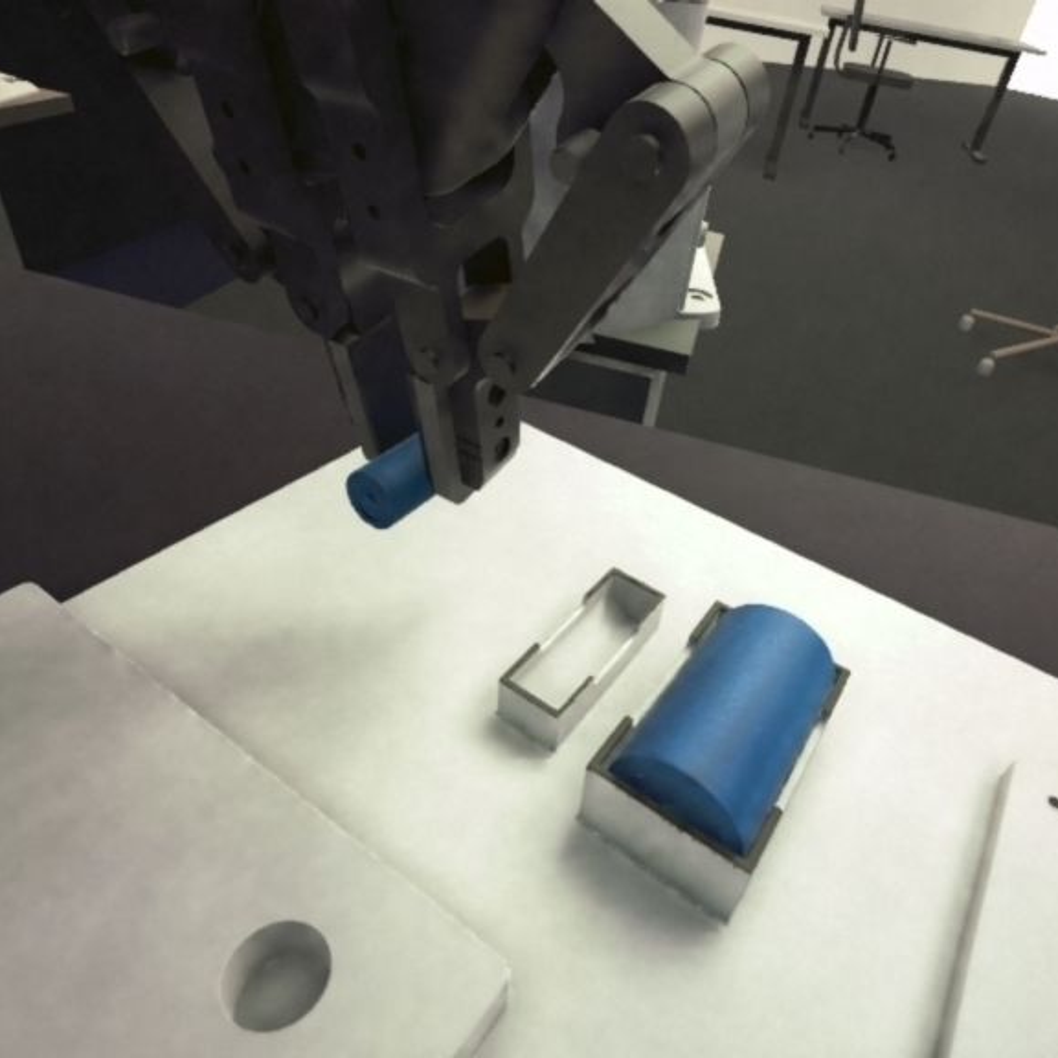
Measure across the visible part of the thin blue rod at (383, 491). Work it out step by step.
Actual size ≈ 1.8 cm
Opposite edges: (354, 509), (424, 467)
Size in the image = √((424 − 354)² + (509 − 467)²) = 82 px
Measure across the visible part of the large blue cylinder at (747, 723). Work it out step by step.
Actual size ≈ 3.1 cm
Opposite edges: (675, 676), (797, 755)
Size in the image = √((797 − 675)² + (755 − 676)²) = 145 px
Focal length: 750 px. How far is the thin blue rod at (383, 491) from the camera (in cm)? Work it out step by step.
Depth = focal length × actual size ÷ size in the image = 750 × 1.8 ÷ 82 = 16.5 cm
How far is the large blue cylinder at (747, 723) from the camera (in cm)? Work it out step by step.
Depth = focal length × actual size ÷ size in the image = 750 × 3.1 ÷ 145 = 16.0 cm
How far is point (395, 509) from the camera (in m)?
0.165
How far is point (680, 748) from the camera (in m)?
0.152
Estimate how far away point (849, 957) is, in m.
0.156
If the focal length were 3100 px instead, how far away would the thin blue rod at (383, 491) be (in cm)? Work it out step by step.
Depth = focal length × actual size ÷ size in the image = 3100 × 1.8 ÷ 82 = 68.0 cm
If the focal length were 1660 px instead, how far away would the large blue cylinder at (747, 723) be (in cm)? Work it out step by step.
Depth = focal length × actual size ÷ size in the image = 1660 × 3.1 ÷ 145 = 35.5 cm
